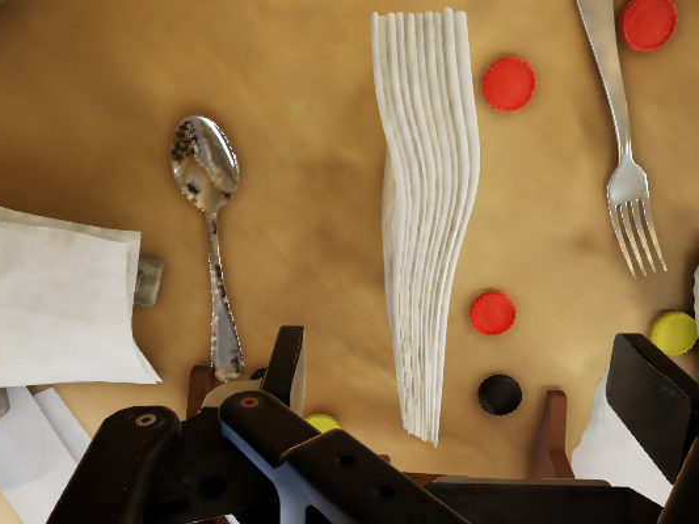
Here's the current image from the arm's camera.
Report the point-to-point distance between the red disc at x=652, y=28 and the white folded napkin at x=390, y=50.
~22.8 cm
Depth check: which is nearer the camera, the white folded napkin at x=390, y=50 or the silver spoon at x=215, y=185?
the white folded napkin
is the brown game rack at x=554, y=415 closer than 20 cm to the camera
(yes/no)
no
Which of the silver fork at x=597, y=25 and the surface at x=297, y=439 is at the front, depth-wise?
the surface at x=297, y=439
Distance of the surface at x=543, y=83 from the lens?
~34.2 cm
